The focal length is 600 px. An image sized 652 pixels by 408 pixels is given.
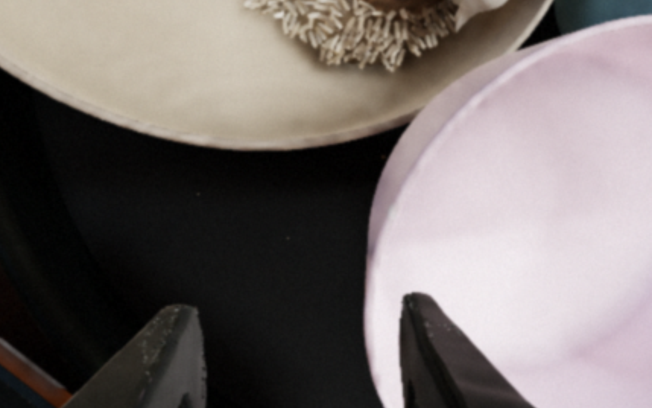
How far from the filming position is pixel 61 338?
6.51 inches

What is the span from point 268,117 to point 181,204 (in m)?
0.039

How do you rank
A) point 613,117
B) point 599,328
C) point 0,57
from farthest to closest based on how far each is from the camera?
point 599,328 > point 613,117 > point 0,57

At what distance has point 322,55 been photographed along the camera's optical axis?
196 millimetres

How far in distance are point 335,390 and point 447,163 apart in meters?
0.078

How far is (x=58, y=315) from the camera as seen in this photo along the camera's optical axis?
6.58 inches

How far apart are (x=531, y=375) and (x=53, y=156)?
0.165 metres

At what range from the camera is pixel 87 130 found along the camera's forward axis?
198 mm

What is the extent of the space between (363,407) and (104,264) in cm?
9.1

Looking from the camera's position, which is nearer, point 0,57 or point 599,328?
point 0,57

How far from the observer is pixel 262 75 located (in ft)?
0.646

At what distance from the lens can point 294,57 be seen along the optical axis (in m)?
0.200

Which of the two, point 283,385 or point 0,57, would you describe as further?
point 283,385

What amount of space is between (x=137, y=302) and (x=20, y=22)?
0.292 feet

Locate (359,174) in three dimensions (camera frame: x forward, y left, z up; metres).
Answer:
(0.199, -0.011, 0.010)

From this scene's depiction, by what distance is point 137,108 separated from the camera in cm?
17.7

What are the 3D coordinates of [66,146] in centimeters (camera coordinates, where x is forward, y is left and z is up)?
(19.7, 8.3, 1.8)

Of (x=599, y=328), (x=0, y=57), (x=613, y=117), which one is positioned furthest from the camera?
(x=599, y=328)

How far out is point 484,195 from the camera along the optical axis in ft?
0.554

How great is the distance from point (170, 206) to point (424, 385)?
13.8 cm

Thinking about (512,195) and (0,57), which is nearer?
(0,57)

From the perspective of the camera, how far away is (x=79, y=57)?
183 millimetres

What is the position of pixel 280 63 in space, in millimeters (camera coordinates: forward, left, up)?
(199, 15, 47)
